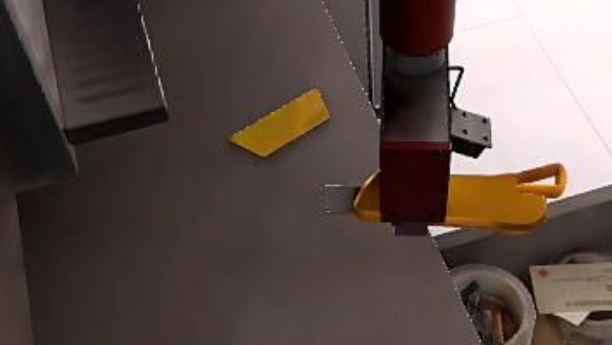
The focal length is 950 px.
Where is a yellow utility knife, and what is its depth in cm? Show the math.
Pixel: (502, 194)
Opposite edges: (494, 174), (501, 232)
Apparent size = √((501 - 494)² + (232 - 174)²) = 58 px
Real size ≈ 4.5 cm
Distance = focal length × real size / apparent size = 950 × 4.5 / 58 = 73.7 cm
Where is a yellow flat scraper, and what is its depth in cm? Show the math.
Pixel: (307, 106)
Opposite edges: (244, 149), (323, 103)
Apparent size = √((323 - 244)² + (149 - 103)²) = 91 px
Real size ≈ 9.1 cm
Distance = focal length × real size / apparent size = 950 × 9.1 / 91 = 95.0 cm
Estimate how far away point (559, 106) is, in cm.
223.5
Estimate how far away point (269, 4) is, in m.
1.015
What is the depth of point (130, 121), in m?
0.749
